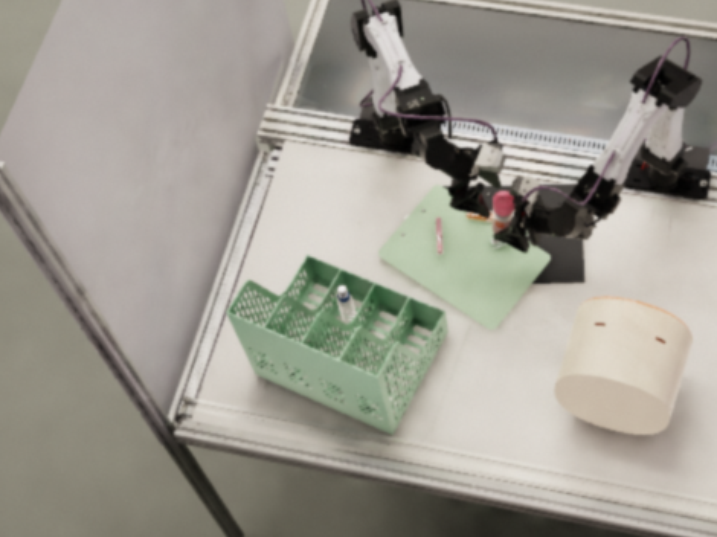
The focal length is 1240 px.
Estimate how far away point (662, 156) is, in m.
2.56
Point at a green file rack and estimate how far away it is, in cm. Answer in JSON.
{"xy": [356, 379], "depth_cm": 231.4}
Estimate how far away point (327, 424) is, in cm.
252.1
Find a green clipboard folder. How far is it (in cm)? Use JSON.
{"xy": [476, 272], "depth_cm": 264.5}
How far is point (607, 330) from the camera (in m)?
2.30
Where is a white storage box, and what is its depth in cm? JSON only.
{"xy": [614, 362], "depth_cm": 226.5}
